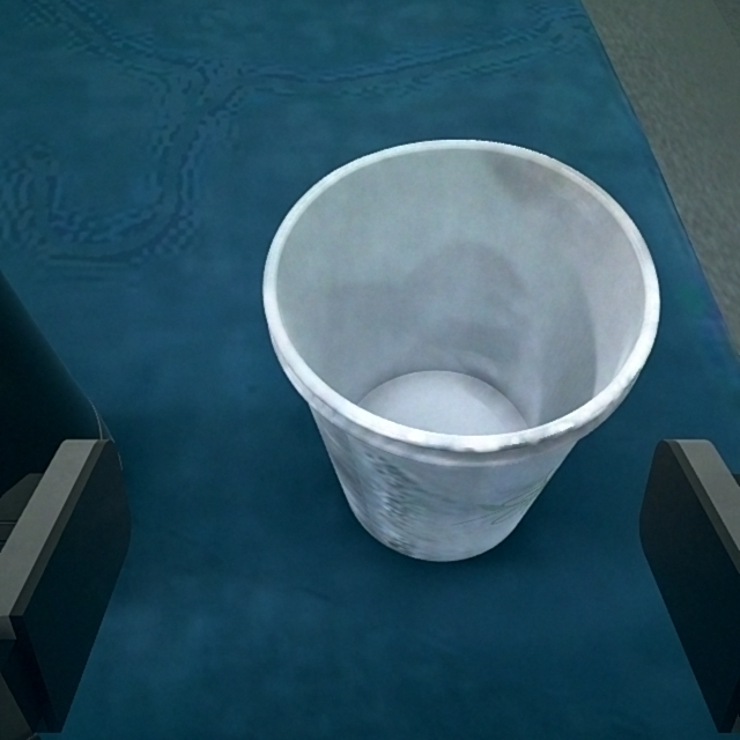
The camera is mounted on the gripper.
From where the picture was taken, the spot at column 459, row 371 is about 0.227 metres away.
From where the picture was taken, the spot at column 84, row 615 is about 0.111 metres away.
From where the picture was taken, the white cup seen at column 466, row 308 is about 0.206 metres away.
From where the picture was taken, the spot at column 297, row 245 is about 0.161 metres away.
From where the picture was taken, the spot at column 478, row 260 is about 0.192 metres away.
